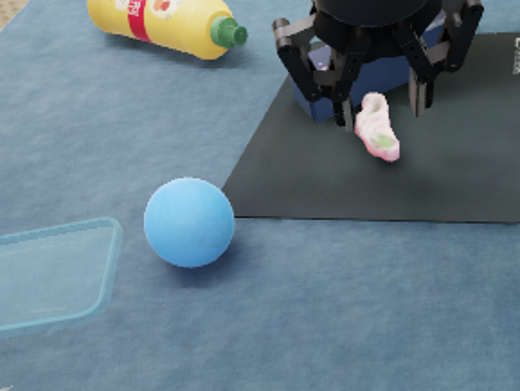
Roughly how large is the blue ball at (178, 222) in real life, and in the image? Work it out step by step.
True size ≈ 6.1 cm
Endpoints: (143, 222), (233, 222)
Size in pixels = 233 - 143 = 90 px
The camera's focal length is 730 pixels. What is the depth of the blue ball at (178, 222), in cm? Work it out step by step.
Depth = focal length × true size / size in pixels = 730 × 6.1 / 90 = 49.5 cm
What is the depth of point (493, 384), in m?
0.411
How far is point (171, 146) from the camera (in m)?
0.664
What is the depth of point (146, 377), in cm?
45.9
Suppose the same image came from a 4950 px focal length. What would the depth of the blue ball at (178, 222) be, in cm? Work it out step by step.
Depth = focal length × true size / size in pixels = 4950 × 6.1 / 90 = 335.5 cm
